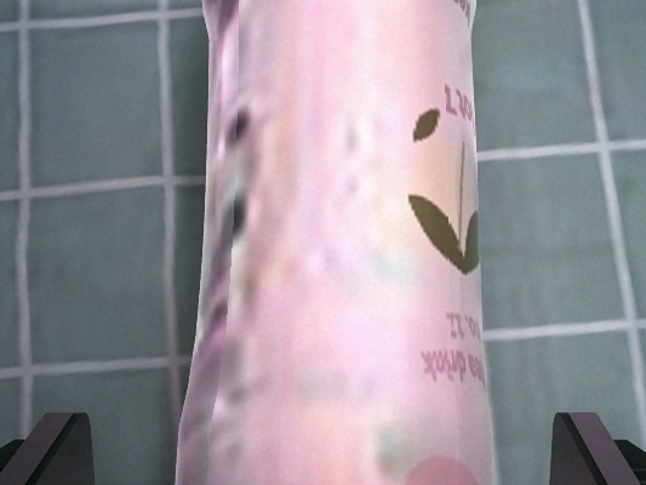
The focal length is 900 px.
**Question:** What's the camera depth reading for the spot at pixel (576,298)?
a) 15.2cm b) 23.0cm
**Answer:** b) 23.0cm

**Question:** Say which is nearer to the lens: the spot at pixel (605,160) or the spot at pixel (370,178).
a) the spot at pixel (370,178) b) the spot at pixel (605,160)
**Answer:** a) the spot at pixel (370,178)

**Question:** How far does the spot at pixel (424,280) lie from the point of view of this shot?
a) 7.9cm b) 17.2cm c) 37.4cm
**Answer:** b) 17.2cm

